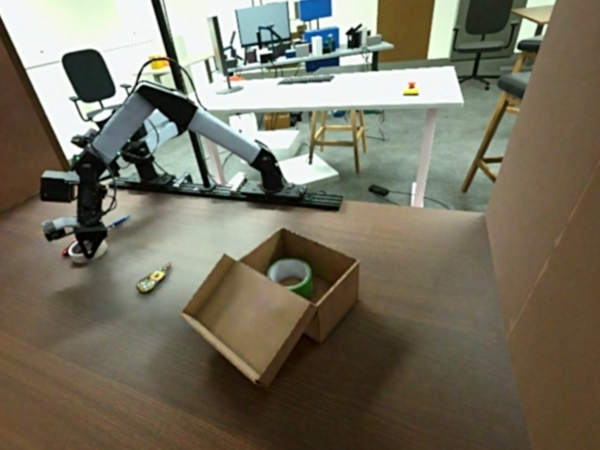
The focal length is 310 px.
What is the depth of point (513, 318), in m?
0.496
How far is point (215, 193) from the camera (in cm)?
102.7
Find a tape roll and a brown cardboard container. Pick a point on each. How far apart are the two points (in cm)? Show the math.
Tape roll: pixel (73, 250), depth ~ 87.2 cm
Brown cardboard container: pixel (253, 341), depth ~ 50.5 cm
Offset across the image ~ 52.8 cm
Depth offset = 87.2 - 50.5 = 36.7 cm
Distance = sqrt(offset across the image**2 + depth offset**2) = sqrt(52.8**2 + 36.7**2) = 64.3 cm
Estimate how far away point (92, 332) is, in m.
0.646
